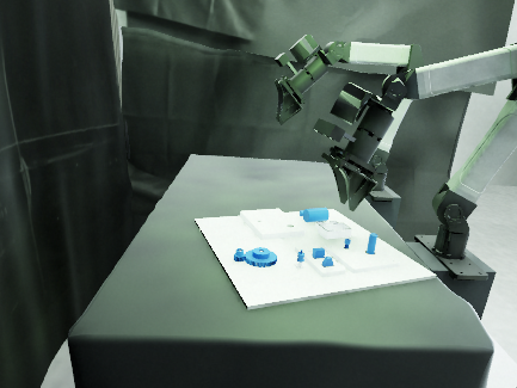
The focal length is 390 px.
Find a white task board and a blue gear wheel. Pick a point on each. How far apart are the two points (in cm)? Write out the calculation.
White task board: pixel (270, 226), depth ~ 88.4 cm
Blue gear wheel: pixel (254, 253), depth ~ 73.3 cm
Offset across the image ~ 5.7 cm
Depth offset = 88.4 - 73.3 = 15.1 cm
Total distance = sqrt(offset across the image**2 + depth offset**2) = sqrt(5.7**2 + 15.1**2) = 16.1 cm
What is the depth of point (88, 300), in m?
1.812
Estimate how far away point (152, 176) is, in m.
2.163
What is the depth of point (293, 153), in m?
2.228
